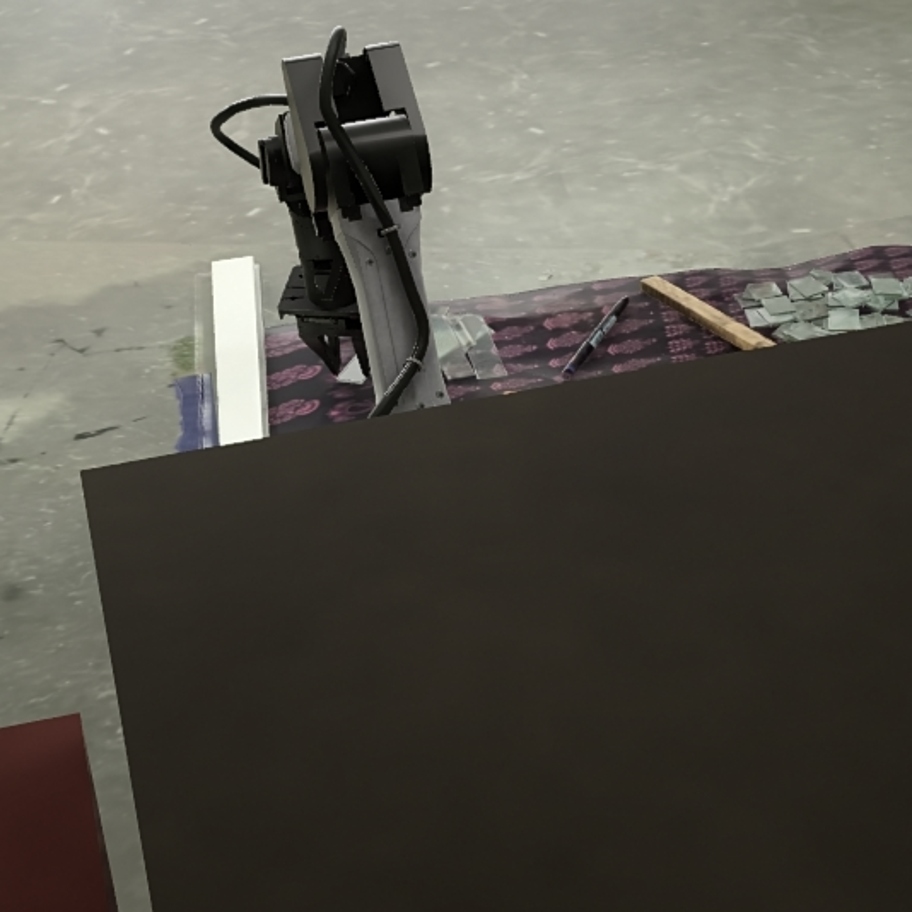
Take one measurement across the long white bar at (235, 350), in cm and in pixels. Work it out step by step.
True size: about 4.8 cm
Edge pixels: (215, 351), (264, 349)
Size in pixels = sqrt((264 - 215)^2 + (351 - 349)^2) = 49 px
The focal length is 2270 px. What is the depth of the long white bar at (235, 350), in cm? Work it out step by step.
Depth = focal length * true size / size in pixels = 2270 * 4.8 / 49 = 222.4 cm
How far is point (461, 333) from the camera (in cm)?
215.5
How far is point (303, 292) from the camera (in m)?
2.058
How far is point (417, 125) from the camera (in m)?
1.689
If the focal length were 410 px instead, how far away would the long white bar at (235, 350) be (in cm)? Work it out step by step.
Depth = focal length * true size / size in pixels = 410 * 4.8 / 49 = 40.2 cm
